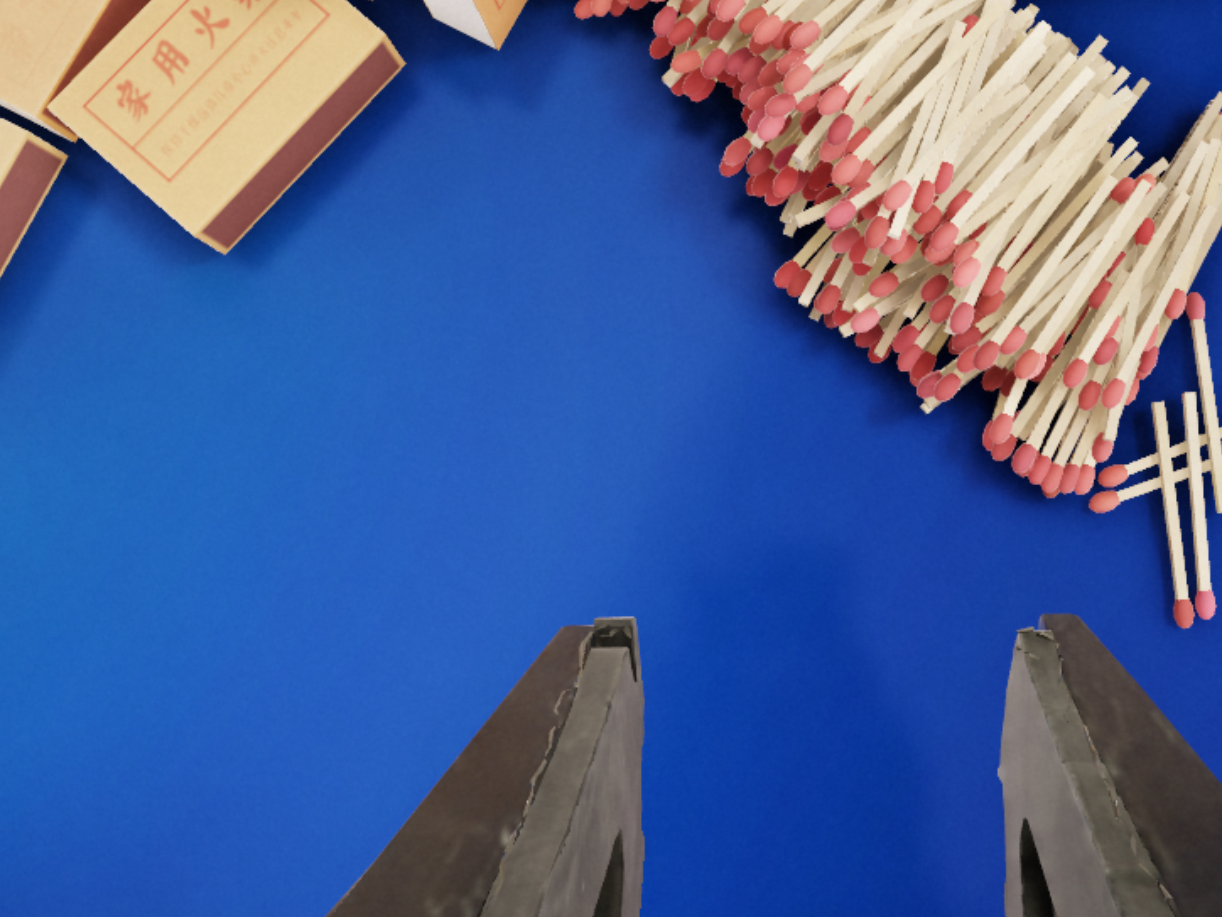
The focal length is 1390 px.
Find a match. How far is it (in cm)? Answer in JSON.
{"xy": [854, 161], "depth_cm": 23.0}
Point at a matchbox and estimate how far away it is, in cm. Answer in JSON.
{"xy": [289, 83], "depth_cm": 25.0}
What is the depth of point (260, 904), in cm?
24.7
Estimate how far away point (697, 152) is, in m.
0.27
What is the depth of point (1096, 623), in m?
0.26
